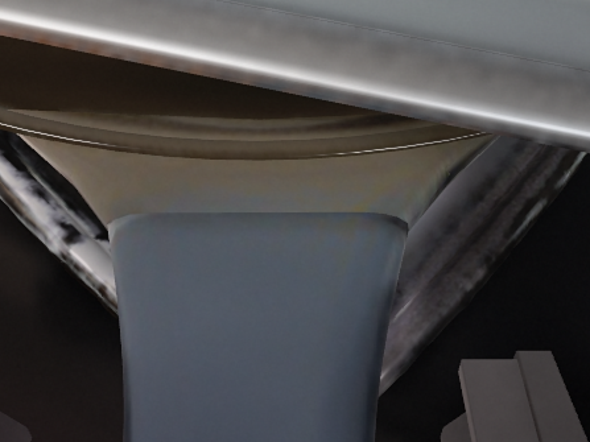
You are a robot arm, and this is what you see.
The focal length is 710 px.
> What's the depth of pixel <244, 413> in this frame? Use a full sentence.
Measured from the camera, pixel <244, 413> is 10.8cm away.
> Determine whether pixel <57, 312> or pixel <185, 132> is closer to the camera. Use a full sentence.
In the comparison between pixel <57, 312> and pixel <185, 132>, the closer to the camera is pixel <185, 132>.
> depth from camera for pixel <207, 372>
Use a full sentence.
From where the picture was taken, pixel <207, 372> is about 11.1cm away.
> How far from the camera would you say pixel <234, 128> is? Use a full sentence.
Pixel <234, 128> sits 13.1cm from the camera.
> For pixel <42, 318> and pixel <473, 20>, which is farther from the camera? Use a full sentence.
Between pixel <42, 318> and pixel <473, 20>, the one lying at greater depth is pixel <42, 318>.
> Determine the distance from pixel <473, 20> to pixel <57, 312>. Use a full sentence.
Pixel <473, 20> and pixel <57, 312> sit about 21.1cm from each other.
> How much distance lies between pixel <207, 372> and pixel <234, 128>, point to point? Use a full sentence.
Between pixel <207, 372> and pixel <234, 128>, the distance is 4.5cm.
